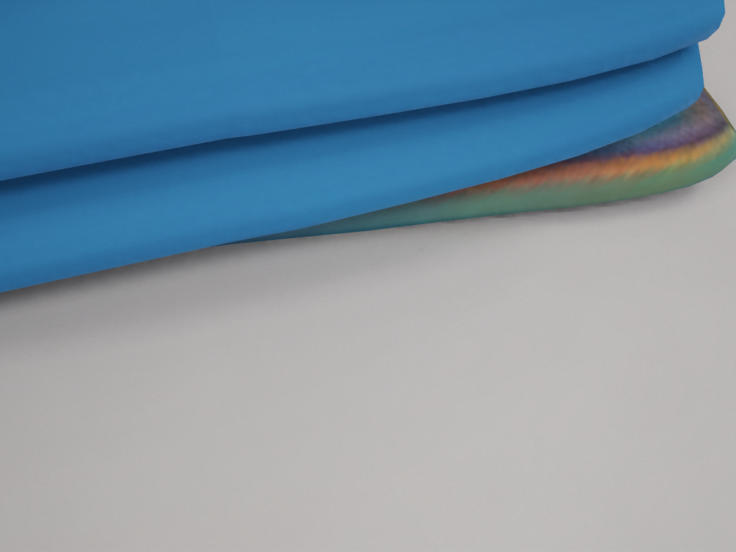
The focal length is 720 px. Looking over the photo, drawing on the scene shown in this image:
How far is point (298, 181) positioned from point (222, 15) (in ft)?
0.094

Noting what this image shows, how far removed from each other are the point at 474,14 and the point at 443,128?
20mm

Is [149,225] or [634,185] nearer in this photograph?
[149,225]

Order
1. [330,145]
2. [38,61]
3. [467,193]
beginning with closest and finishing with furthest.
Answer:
1. [38,61]
2. [330,145]
3. [467,193]

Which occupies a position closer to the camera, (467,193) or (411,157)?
(411,157)

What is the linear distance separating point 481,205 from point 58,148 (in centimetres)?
8.7

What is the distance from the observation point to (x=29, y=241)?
111 mm

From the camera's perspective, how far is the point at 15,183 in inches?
4.49

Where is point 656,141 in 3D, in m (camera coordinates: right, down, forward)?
(0.067, -0.031, 0.166)

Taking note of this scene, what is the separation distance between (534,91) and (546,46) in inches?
0.56

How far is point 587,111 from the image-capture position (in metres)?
0.139

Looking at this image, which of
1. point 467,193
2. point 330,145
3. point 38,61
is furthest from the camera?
point 467,193

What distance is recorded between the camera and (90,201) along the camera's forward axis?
0.114 m

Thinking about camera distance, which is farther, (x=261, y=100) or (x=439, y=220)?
(x=439, y=220)

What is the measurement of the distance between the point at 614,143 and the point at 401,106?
0.066 m

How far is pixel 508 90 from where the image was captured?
5.07 inches

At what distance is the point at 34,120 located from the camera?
3.99 inches

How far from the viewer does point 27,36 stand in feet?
0.350

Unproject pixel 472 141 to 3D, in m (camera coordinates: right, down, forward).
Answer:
(0.019, -0.025, 0.132)

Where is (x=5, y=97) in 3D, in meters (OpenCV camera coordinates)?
(-0.050, -0.025, 0.101)

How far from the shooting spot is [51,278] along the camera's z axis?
117 millimetres

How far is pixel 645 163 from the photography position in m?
0.163

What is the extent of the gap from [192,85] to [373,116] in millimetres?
36
